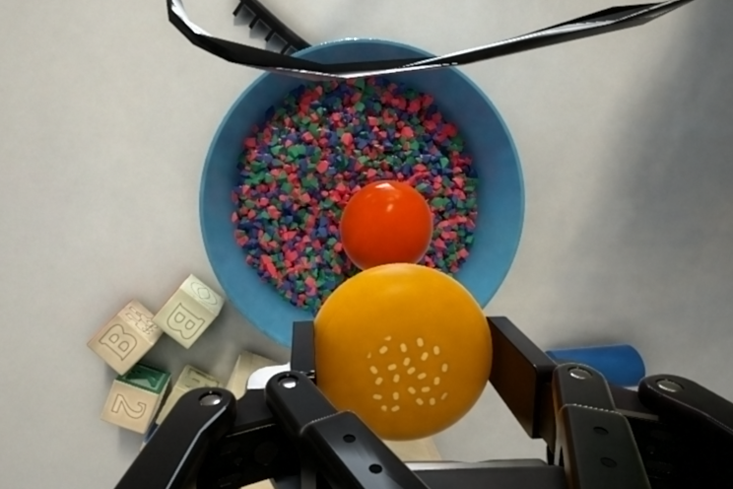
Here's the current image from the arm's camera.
1. In the gripper's frame, what's the up/down move from the current aim to the blue bowl at pixel (504,186)?
4.2 centimeters up
2. To point directly at the orange ball, which way does the arm need to shift in the wrist camera view, upward or downward?
Up
3. Gripper fingertips — closer to the letter block at pixel (141,335) or the alphabet block at pixel (197,313)?
The alphabet block
4. What lateral offset do the fingertips have to make up to be aligned with the blue bowl at pixel (504,186)?
7.9 centimeters right
5. If the end effector travels 10 centimeters straight along where it's pointed, does it stop short of the orange ball? True or false?
False
6. What's the depth of the blue bowl at pixel (504,186) in this frame?
About 26.0 centimeters
